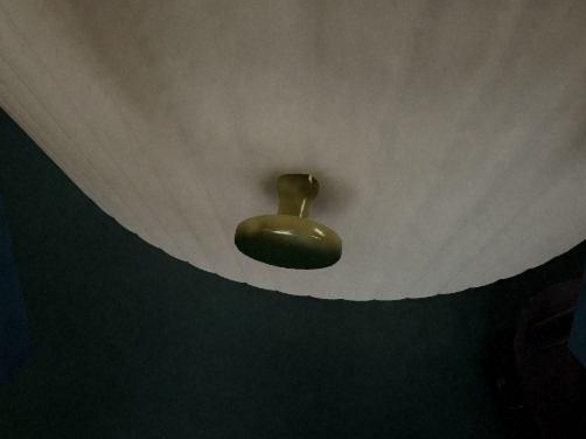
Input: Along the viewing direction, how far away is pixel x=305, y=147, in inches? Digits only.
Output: 3.7
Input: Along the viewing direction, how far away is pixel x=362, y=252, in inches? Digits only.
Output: 5.9
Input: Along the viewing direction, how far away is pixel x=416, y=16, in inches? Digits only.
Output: 2.4
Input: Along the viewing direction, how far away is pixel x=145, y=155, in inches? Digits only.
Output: 4.7
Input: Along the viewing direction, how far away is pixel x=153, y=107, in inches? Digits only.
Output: 3.7
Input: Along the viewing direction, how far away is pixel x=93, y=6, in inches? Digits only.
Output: 2.8
